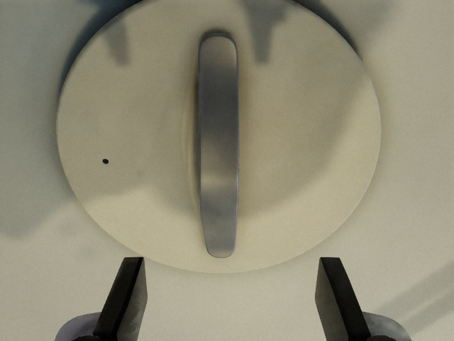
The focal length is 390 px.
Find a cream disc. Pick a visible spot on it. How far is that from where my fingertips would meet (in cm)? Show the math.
Where the fingertips would meet: at (231, 265), depth ~ 15.6 cm
Cream disc: at (241, 150), depth ~ 24.4 cm
Ahead = object depth - fingertip depth = 24.4 - 15.6 = 8.8 cm
Right of the fingertips ~ 0.7 cm
Down from the fingertips ~ -5.0 cm
Straight-line distance = sqrt(ahead**2 + right**2 + down**2) = sqrt(8.8**2 + 0.7**2 + (-5.0)**2) = 10.1 cm
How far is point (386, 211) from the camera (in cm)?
29.4
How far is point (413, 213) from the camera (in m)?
0.29
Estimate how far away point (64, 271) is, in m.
0.32
